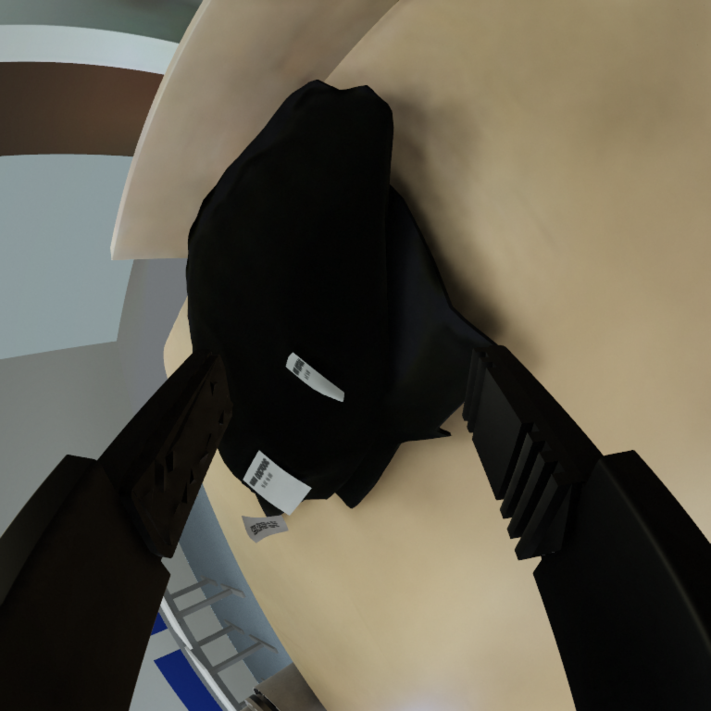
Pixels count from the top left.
Input: Estimate how far point x=561, y=324 lies from point x=587, y=324 in the physical scene.
Output: 0.014 meters.
Input: Estimate, in the real 3D scene, the distance from point x=190, y=305 to point x=206, y=85.
Output: 0.265 meters.
Input: closest to cam between point x=296, y=183 and point x=561, y=324?
Output: Point x=561, y=324.
